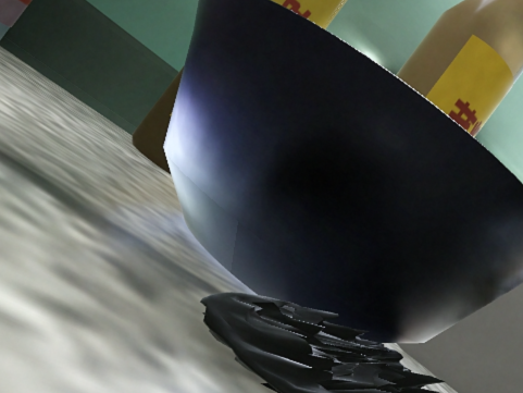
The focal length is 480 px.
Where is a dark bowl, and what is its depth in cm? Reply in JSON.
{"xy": [391, 225], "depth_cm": 15.7}
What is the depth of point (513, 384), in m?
0.299
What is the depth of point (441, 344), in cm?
30.5
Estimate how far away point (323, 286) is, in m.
0.168
